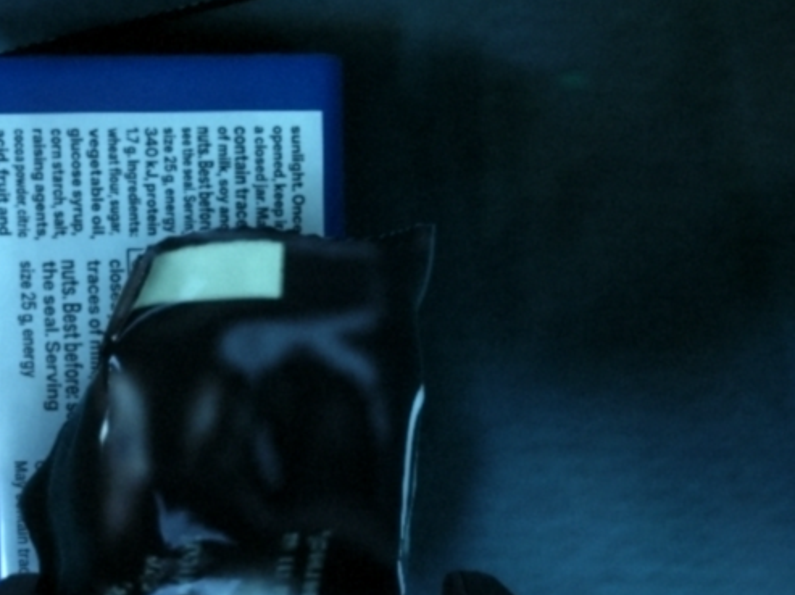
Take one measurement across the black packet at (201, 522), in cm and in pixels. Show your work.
True size ~ 3.0 cm
Endpoints: (22, 522), (409, 522)
Apparent size = 409 - 22 = 387 px
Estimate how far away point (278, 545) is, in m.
0.078
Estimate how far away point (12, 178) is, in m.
0.115
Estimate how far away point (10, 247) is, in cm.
11.5
